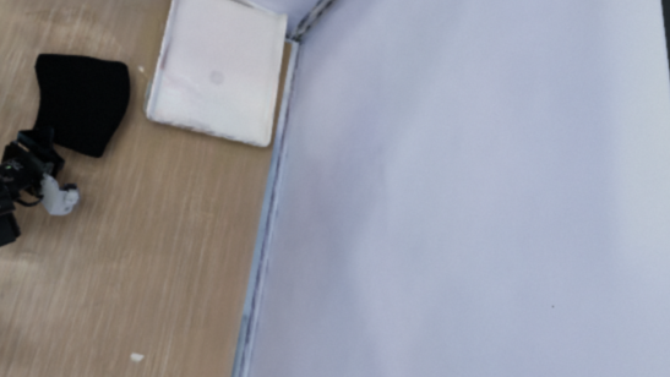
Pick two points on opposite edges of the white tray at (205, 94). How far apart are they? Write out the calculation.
Actual size ≈ 29.0 cm
Edges: (161, 46), (279, 73)
Size in the image = √((279 - 161)² + (73 - 46)²) = 121 px
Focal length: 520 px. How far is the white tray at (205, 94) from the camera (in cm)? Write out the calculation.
Distance from the camera = focal length × actual size / size in the image = 520 × 29.0 / 121 = 124.6 cm
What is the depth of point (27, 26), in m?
1.099
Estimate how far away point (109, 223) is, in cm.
107.2
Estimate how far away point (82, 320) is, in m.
1.004
